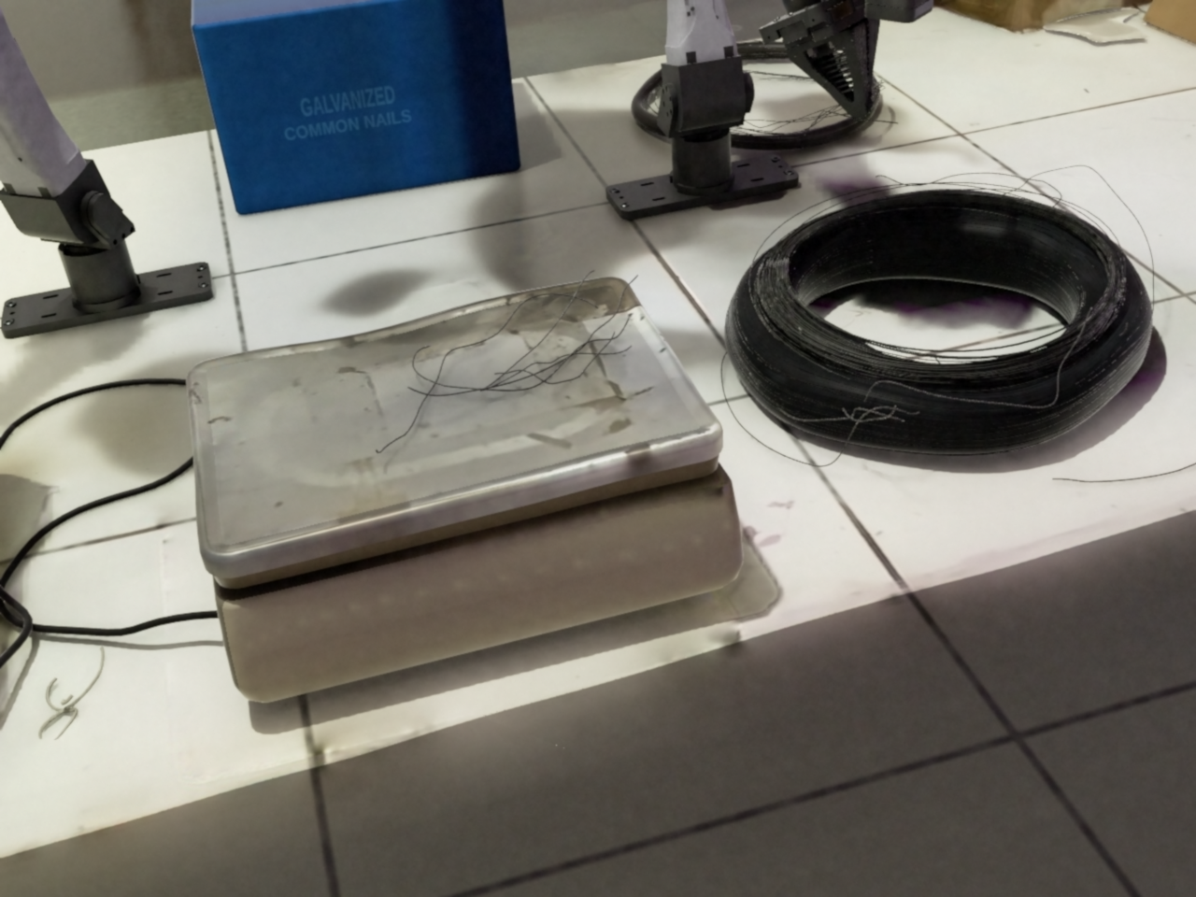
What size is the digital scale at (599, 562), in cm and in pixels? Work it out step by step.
Actual size ≈ 33.4 cm
Opposite edges: (223, 643), (739, 519)
Apparent size = √((739 - 223)² + (643 - 519)²) = 531 px
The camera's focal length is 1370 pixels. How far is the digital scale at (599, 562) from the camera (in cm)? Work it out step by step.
Depth = focal length · actual size / apparent size = 1370 · 33.4 / 531 = 86.2 cm
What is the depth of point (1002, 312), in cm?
122.5
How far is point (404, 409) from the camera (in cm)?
92.9
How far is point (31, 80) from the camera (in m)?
1.18
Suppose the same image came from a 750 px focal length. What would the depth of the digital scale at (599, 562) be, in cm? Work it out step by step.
Depth = focal length · actual size / apparent size = 750 · 33.4 / 531 = 47.2 cm
